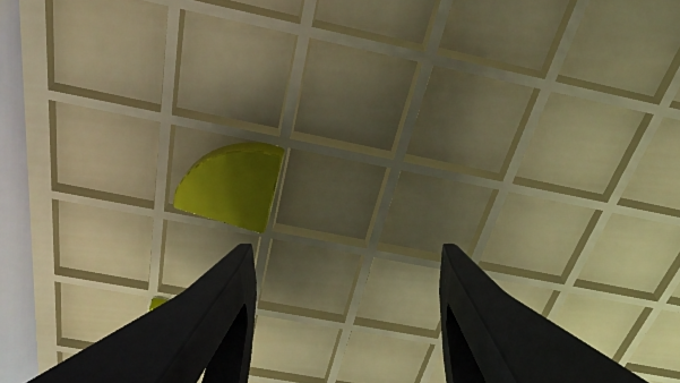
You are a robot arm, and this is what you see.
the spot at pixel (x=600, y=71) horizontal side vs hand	Right
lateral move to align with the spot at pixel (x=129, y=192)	5.9 cm to the left
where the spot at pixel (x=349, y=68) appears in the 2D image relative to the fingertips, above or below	Above
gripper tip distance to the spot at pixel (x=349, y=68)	4.7 cm
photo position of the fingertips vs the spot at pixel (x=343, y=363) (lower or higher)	Higher
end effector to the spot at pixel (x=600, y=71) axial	3.1 cm
